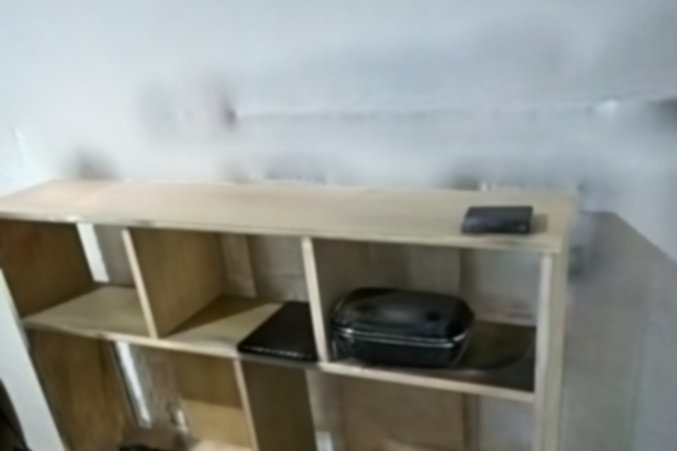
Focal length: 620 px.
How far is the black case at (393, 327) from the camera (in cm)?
112.5
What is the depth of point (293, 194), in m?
1.227
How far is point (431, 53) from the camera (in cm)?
112.0
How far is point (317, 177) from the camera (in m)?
1.316
